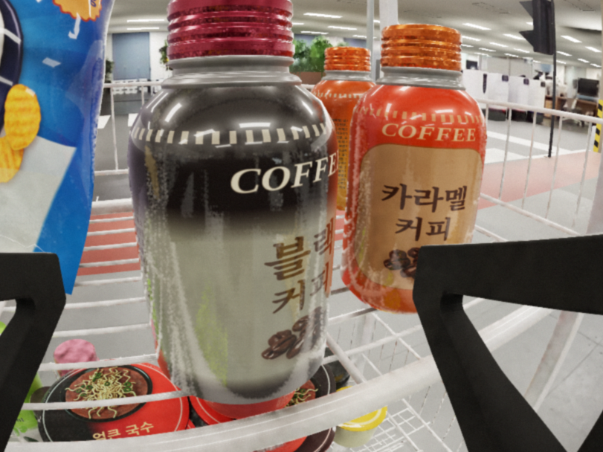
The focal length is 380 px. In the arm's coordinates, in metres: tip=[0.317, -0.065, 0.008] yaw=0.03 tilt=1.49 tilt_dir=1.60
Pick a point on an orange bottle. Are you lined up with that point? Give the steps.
Orange bottle: at (398, 167)
Spot straight below the gripper: (239, 432)
Offset right in the image ≈ 0.061 m
Offset up in the image ≈ 0.062 m
Image right, in the arm's axes = (cos(yaw), sin(yaw)) = (cos(0.03), sin(0.03)) = (1.000, 0.030)
Image up, in the arm's axes = (-sin(yaw), cos(yaw)) = (-0.030, 1.000)
Move = offset right · image right + offset up · image up = 0.061 · (1.000, 0.030) + 0.062 · (-0.030, 1.000) = (0.059, 0.064) m
Goal = tip + move = (0.317, -0.065) + (0.059, 0.064) = (0.376, -0.001) m
Distance to move = √(0.059² + 0.064²) = 0.087 m
Lined up (within 0.02 m)? 0.087 ≥ 0.02, so no
